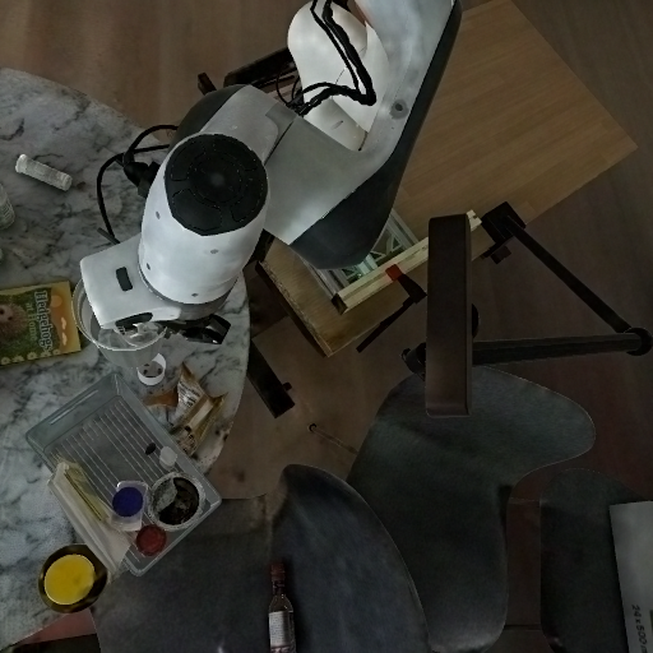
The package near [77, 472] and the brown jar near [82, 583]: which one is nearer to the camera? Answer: That would be the brown jar.
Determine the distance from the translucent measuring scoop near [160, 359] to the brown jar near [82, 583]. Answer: Estimated: 37.1 centimeters.
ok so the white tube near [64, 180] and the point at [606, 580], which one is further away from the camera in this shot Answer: The point at [606, 580] is further away.
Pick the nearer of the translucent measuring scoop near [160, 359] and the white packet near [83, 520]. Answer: The white packet, I think.
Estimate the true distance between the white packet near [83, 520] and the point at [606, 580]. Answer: Straight line: 128.1 centimeters.
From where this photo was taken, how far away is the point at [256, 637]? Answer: About 115.5 centimeters.
